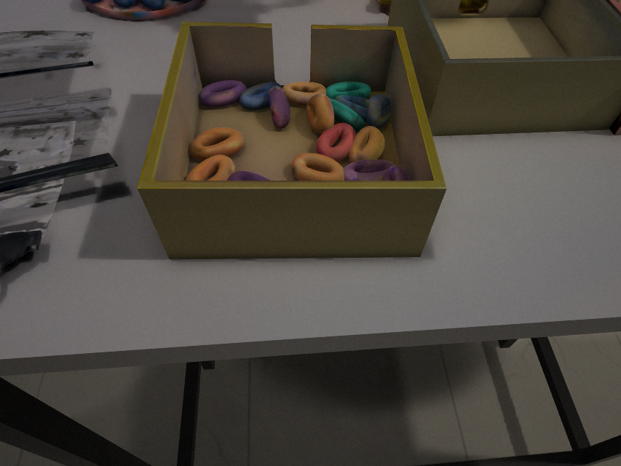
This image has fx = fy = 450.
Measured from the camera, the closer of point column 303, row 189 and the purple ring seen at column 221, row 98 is point column 303, row 189.
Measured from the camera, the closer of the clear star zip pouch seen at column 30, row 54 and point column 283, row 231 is point column 283, row 231.
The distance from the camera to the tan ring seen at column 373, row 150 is 22.5cm.
